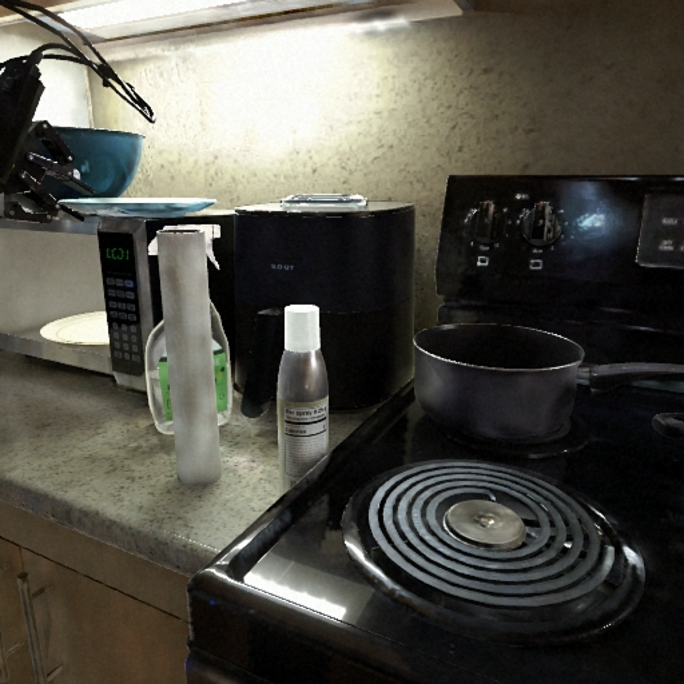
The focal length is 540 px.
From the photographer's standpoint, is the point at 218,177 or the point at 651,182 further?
the point at 218,177

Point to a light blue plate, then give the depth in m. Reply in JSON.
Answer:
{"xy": [173, 205], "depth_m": 0.769}

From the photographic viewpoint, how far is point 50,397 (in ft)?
2.844

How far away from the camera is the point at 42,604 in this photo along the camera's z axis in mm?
716

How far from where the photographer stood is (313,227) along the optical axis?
72.7cm

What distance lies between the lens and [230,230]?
909 mm

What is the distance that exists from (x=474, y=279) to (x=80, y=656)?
73.4 cm

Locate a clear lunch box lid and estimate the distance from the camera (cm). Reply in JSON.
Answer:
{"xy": [339, 202], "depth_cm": 77.8}

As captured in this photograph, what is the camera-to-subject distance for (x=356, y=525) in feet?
1.467

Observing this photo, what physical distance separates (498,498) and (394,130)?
656mm

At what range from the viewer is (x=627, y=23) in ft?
2.467

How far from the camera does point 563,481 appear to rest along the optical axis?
52.8 centimetres

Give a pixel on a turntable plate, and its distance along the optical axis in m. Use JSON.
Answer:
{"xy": [75, 327], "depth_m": 1.059}

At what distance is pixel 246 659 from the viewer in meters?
0.356

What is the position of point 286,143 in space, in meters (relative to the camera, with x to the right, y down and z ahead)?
(-0.105, -0.376, 1.027)

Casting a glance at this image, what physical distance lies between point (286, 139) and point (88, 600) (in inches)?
32.03

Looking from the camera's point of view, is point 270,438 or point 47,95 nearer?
point 270,438

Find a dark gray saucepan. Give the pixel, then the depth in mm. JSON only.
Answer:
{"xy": [527, 401], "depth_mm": 561}

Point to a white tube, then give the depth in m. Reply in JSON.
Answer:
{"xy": [195, 323], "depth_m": 0.562}

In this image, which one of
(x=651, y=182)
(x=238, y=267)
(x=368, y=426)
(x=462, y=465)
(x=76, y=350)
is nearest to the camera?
(x=462, y=465)

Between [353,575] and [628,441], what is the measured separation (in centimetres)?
38.7

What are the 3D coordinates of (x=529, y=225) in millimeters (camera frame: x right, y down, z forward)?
(257, -160, 741)
